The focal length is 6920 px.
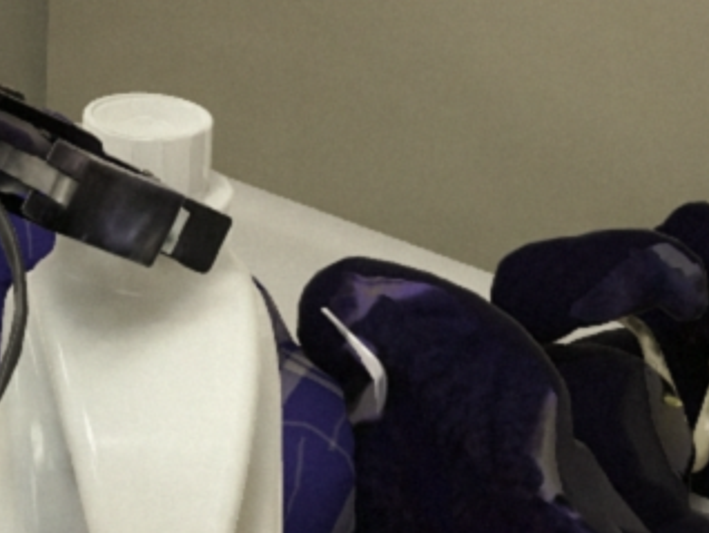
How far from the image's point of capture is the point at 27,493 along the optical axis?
2327mm

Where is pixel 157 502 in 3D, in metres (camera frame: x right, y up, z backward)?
(-0.065, -0.078, -2.282)

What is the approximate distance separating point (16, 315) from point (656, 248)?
604 millimetres

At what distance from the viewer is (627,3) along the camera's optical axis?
3.07 metres

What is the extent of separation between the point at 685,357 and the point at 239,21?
19.14 inches

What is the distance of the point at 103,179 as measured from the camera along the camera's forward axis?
2.24m

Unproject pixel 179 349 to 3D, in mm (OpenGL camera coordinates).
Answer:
(-58, -27, -2304)

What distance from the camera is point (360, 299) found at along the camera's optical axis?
2652 mm

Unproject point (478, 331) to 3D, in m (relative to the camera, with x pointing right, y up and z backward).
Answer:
(0.047, -0.025, -2.625)

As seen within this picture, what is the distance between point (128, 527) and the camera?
228.1cm

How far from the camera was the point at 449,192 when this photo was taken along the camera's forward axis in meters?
3.17

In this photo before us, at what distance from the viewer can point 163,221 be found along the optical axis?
7.453 feet

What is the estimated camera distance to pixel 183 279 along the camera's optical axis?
232.5cm

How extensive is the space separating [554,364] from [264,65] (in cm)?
53.6

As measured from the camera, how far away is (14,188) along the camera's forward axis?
7.411 ft

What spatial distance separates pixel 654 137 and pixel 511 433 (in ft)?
1.66

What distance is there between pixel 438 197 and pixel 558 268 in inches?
19.06
